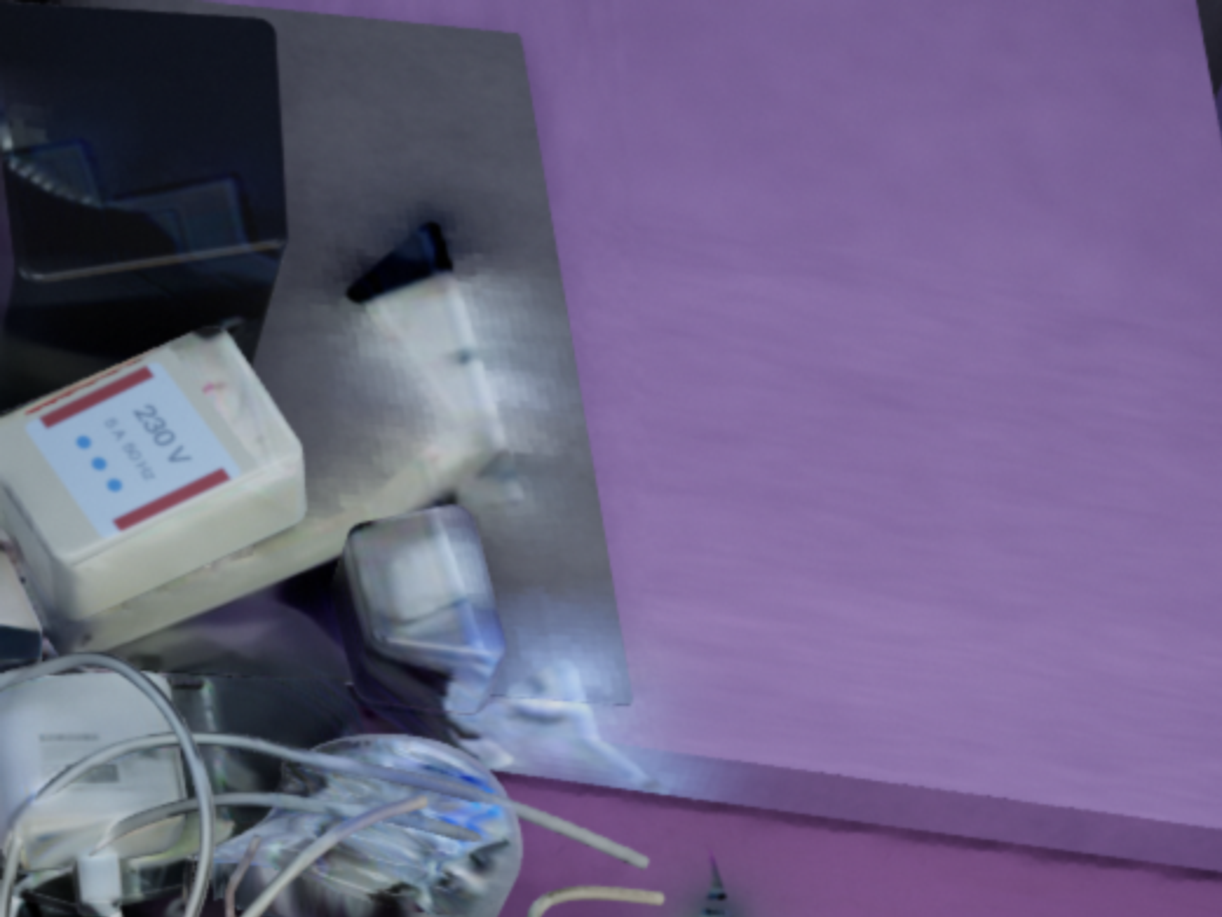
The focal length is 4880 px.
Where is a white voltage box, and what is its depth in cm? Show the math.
Position in the image: (83, 514)
Opposite edges: (6, 532), (278, 411)
Size in pixels = √((278 − 6)² + (532 − 411)²) = 298 px
True size ≈ 7.9 cm
Depth = focal length × true size / size in pixels = 4880 × 7.9 / 298 = 129.4 cm
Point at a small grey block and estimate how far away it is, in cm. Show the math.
Position in the image: (390, 634)
Opposite edges: (395, 516), (440, 710)
Size in pixels = √((440 − 395)² + (710 − 516)²) = 199 px
True size ≈ 5.5 cm
Depth = focal length × true size / size in pixels = 4880 × 5.5 / 199 = 134.9 cm
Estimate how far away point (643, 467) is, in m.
1.409
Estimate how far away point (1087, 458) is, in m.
1.464
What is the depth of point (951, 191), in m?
1.531
